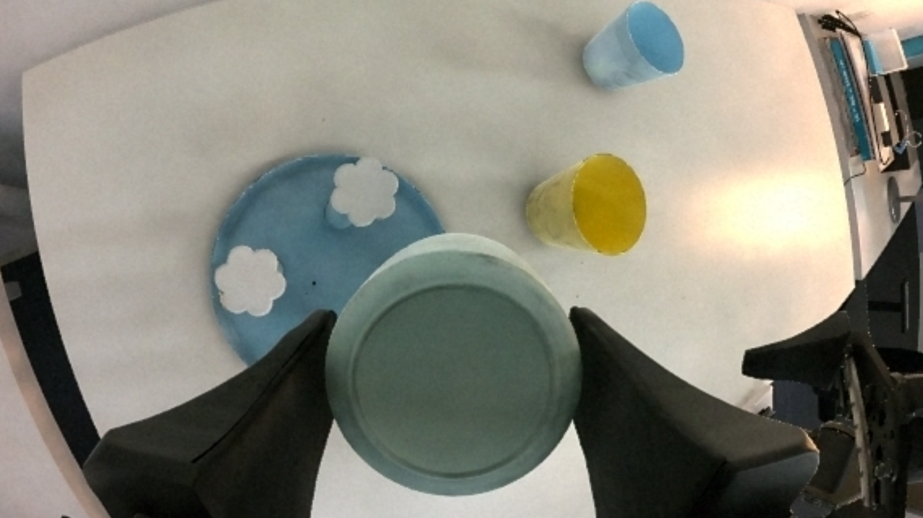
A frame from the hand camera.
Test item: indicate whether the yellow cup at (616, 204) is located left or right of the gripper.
Right.
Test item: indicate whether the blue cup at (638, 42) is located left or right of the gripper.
Right.
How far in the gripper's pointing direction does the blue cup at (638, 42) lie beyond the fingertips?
0.341 m.
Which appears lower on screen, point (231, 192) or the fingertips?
The fingertips.
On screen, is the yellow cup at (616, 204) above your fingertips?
Yes.
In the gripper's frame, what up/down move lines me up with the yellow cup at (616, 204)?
0.040 m down.
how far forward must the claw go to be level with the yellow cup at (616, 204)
0.235 m.
